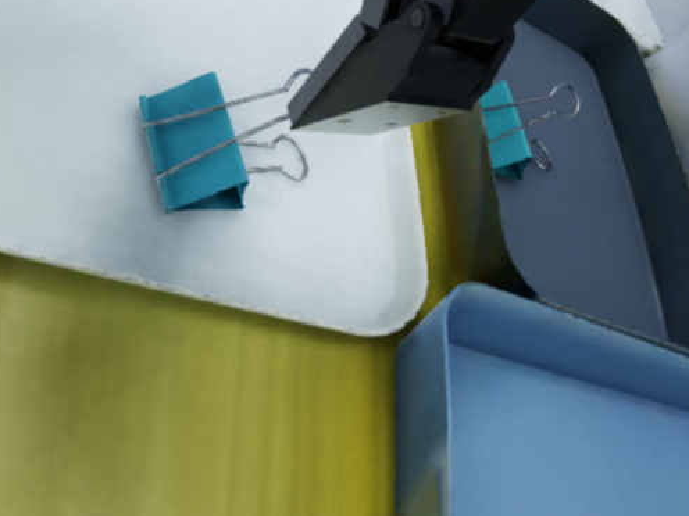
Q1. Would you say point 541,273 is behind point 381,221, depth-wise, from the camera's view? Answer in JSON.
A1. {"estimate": true}

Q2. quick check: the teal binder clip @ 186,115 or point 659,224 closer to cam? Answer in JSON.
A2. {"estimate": "teal binder clip @ 186,115"}

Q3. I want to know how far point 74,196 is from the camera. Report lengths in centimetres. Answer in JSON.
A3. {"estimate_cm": 23.7}

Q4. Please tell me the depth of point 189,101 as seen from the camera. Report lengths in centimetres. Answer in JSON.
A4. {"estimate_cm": 26.4}

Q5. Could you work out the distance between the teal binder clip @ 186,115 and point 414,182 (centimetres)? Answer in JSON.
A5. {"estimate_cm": 10.8}

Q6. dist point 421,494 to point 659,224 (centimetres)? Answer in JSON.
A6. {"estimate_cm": 28.1}

